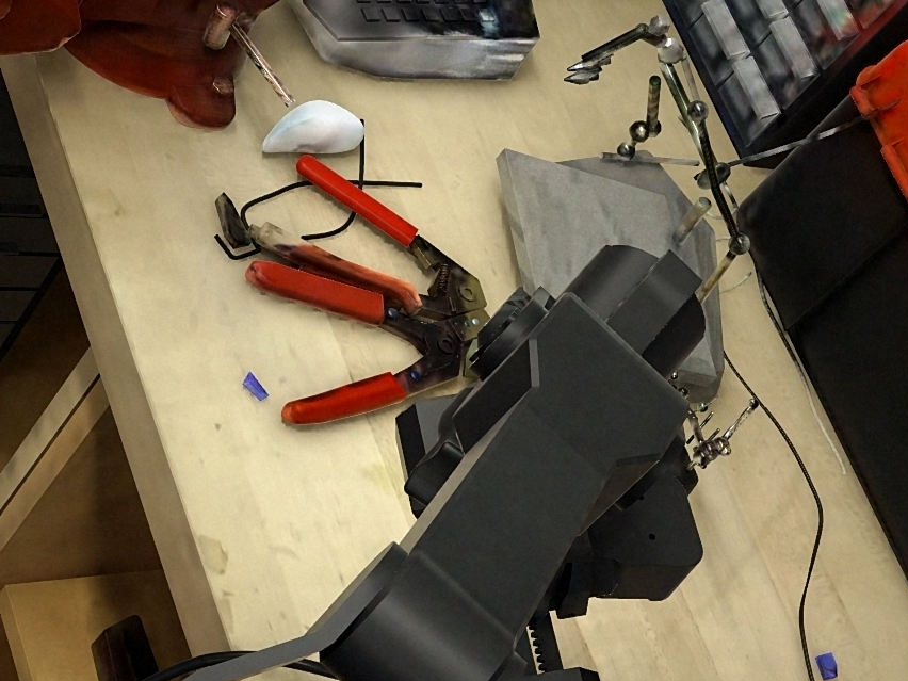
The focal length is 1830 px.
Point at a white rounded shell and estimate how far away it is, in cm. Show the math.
Location: (313, 127)
Edges: (312, 101), (312, 153)
Span in pixels = 153 - 101 = 52 px
Real span ≈ 3.3 cm
Depth = focal length * real span / span in pixels = 1830 * 3.3 / 52 = 116.1 cm
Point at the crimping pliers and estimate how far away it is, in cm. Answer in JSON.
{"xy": [453, 287], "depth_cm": 115.4}
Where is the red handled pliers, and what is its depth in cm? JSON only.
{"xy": [435, 349], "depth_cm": 111.1}
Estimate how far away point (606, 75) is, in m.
1.400
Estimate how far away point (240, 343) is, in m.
1.039
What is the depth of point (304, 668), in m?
0.916
